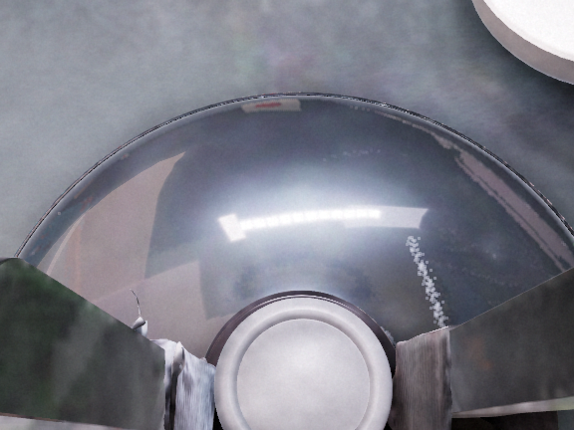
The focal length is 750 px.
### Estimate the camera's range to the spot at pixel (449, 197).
Estimated at 132 mm.

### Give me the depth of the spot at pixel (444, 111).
158 mm from the camera.

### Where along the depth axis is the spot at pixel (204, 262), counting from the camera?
The depth is 127 mm.

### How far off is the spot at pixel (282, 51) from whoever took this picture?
It's 160 mm away.

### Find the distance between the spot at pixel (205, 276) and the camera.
126 mm from the camera.

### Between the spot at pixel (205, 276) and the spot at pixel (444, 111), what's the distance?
It's about 65 mm.

